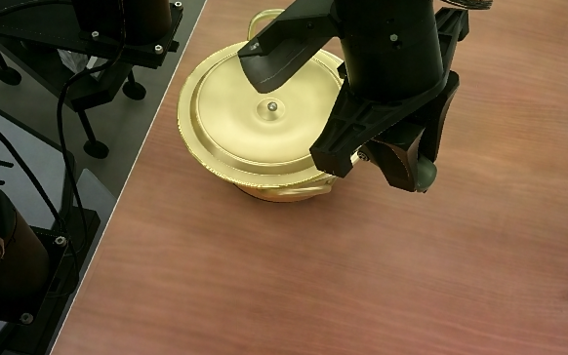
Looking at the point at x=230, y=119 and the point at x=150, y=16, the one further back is the point at x=150, y=16.
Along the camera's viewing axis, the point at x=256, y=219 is 0.55 metres out.
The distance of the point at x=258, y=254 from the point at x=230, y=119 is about 0.13 metres.
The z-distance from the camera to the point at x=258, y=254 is 0.53 metres.
